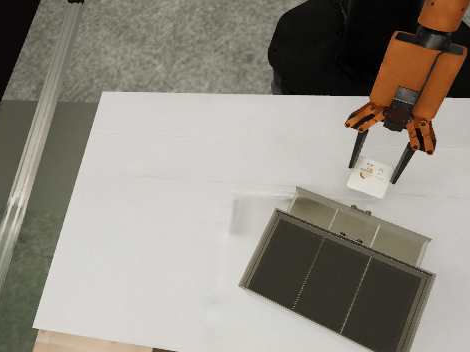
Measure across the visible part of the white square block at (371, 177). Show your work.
Physical span ~ 5.7 cm
Edge pixels: (352, 170), (388, 184)
Span in the image = sqrt((388 - 352)**2 + (184 - 170)**2) = 39 px
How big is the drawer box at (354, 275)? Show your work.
Physical span ~ 23.0 cm
Edge pixels: (263, 232), (424, 308)
Span in the image = sqrt((424 - 263)**2 + (308 - 232)**2) = 178 px
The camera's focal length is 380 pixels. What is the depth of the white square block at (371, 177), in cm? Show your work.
Distance from the camera = focal length * physical span / span in the image = 380 * 5.7 / 39 = 55.5 cm
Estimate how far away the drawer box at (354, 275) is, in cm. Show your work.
Distance from the camera = focal length * physical span / span in the image = 380 * 23.0 / 178 = 49.1 cm
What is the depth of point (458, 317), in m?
0.560
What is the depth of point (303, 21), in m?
1.042
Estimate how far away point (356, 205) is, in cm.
64.2
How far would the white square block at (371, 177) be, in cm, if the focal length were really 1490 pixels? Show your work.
Distance from the camera = focal length * physical span / span in the image = 1490 * 5.7 / 39 = 217.8 cm
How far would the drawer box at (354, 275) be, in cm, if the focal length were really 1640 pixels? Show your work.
Distance from the camera = focal length * physical span / span in the image = 1640 * 23.0 / 178 = 211.9 cm
